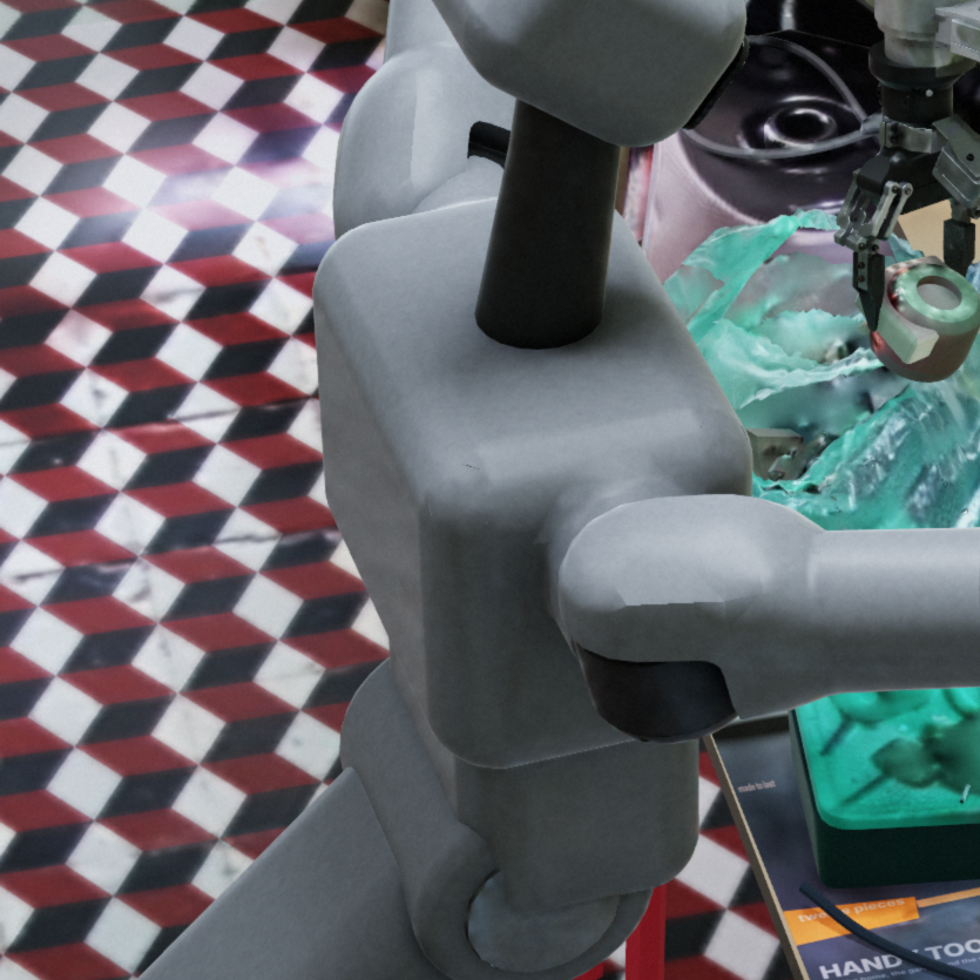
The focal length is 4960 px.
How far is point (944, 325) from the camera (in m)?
3.466
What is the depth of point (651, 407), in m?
2.807
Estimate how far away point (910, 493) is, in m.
3.517
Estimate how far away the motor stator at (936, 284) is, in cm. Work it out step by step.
Actual size ≈ 7.3 cm
Opposite edges: (913, 259), (979, 333)
Size in the image = √((979 − 913)² + (333 − 259)²) = 99 px
Distance from the camera = focal length × actual size ÷ size in the image = 4960 × 7.3 ÷ 99 = 365.7 cm
